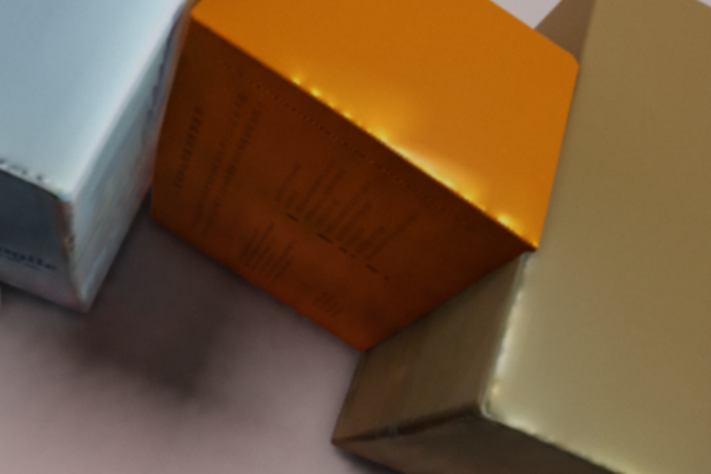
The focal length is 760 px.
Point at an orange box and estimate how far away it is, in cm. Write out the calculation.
Location: (314, 259)
Edges: (162, 124), (437, 305)
Apparent size = sqrt((437 - 162)^2 + (305 - 124)^2) = 329 px
Real size ≈ 20.2 cm
Depth = focal length * real size / apparent size = 760 * 20.2 / 329 = 46.7 cm
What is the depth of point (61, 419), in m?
0.528
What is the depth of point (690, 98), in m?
0.444
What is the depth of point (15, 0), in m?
0.348
